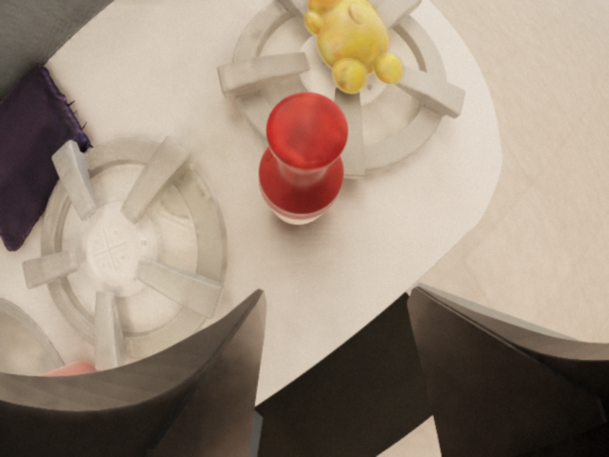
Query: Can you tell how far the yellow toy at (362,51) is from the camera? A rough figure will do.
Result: Close to 13 cm.
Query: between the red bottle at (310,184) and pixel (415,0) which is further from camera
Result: I'd go with pixel (415,0).
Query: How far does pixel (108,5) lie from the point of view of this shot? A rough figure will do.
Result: The depth is 17 cm.
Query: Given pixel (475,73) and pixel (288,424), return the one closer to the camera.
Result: The nearer one is pixel (475,73).
